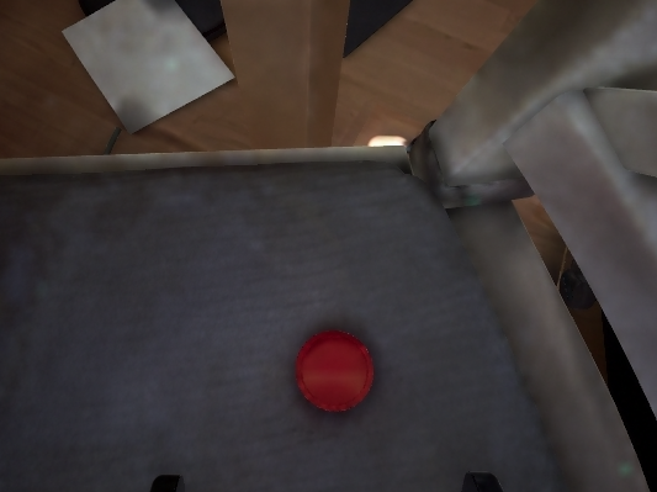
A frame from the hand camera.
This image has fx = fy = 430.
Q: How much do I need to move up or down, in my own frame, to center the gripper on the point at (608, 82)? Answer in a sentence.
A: In end-effector coordinates, the vertical delta from the gripper's pointing axis to the point at (608, 82) is 10.4 cm up.
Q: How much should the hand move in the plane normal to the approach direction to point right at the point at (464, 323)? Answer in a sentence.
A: Pointing the fingers straight at the point at (464, 323) calls for a shift of 6.7 cm right and 0.5 cm up.
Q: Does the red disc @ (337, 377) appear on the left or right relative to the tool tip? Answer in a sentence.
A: With the gripper as reference, the red disc @ (337, 377) sits to the right.
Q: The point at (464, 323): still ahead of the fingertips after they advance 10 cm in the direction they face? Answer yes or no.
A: No.
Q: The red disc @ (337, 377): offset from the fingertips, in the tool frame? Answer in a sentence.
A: The hand-frame displacement from the fingertips to the red disc @ (337, 377) is 1.1 cm right, 1.4 cm down and 5.6 cm forward.
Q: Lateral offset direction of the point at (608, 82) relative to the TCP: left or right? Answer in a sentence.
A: Relative to my fingers, the point at (608, 82) is on my right.
